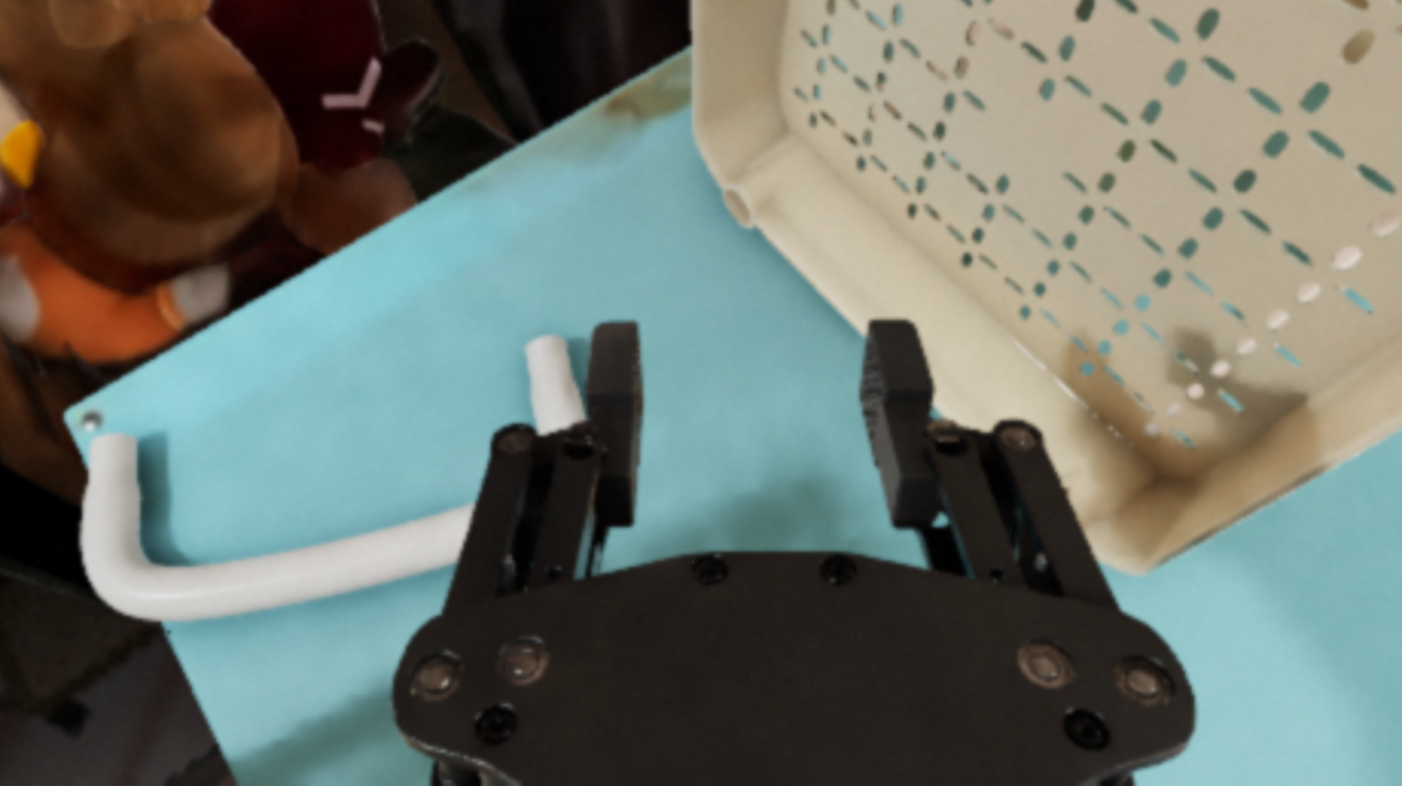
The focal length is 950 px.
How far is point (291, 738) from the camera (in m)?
0.356
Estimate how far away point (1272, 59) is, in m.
0.231
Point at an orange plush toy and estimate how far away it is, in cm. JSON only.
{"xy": [35, 284], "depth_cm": 57.6}
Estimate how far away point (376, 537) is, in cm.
37.0
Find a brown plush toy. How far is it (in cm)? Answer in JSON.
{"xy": [144, 53], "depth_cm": 52.1}
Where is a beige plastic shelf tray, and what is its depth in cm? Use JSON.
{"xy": [1366, 370], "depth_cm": 25.7}
